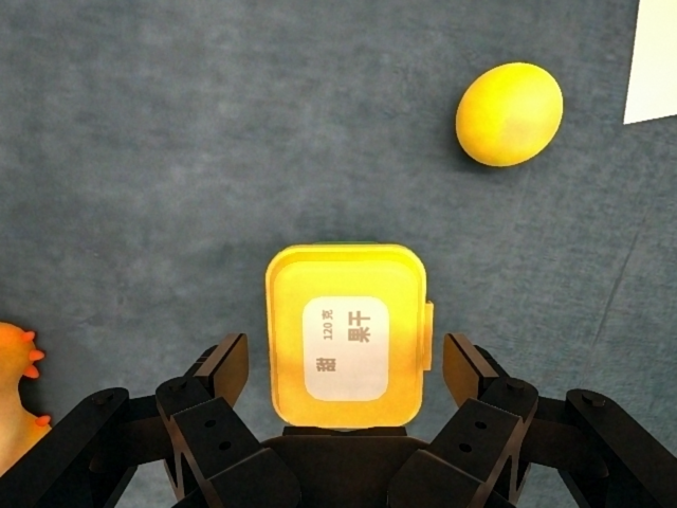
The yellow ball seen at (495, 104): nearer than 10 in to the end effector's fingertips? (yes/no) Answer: Yes.
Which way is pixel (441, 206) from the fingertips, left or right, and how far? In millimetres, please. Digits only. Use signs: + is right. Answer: 61
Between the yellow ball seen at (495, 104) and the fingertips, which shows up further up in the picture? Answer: The yellow ball seen at (495, 104).
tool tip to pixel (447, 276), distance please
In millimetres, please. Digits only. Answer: 100
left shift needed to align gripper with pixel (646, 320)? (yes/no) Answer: No.
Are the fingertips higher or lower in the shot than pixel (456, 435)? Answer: Higher.
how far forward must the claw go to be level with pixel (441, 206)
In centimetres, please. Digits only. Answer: 7
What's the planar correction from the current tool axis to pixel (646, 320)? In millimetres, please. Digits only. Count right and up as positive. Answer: (200, -13)
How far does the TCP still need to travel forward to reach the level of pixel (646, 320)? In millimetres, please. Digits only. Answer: 71
